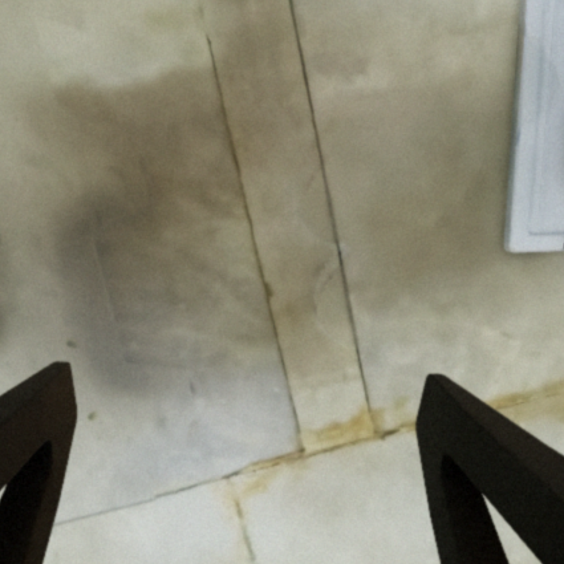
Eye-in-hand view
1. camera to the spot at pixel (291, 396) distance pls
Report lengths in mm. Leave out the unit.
648
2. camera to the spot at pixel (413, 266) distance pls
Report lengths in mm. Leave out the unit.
635
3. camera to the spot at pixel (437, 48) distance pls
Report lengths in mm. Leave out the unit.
587
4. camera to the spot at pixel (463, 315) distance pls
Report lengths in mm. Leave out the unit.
656
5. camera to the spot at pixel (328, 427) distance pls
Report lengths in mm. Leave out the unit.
663
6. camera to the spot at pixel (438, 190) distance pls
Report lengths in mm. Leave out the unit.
620
